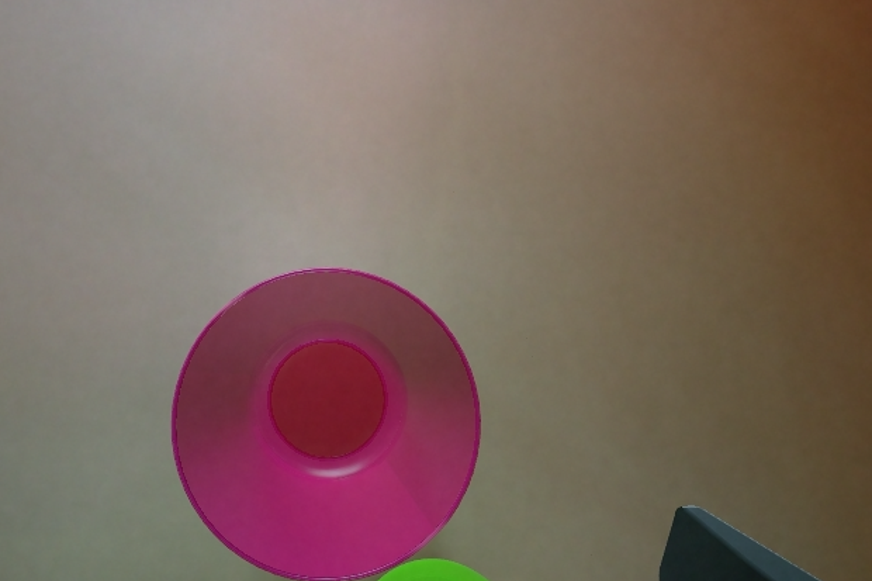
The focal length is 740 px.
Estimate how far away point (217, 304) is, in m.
0.272
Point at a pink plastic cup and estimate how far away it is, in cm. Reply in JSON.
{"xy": [287, 470], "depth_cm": 25.9}
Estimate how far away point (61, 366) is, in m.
0.268
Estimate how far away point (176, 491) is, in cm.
26.3
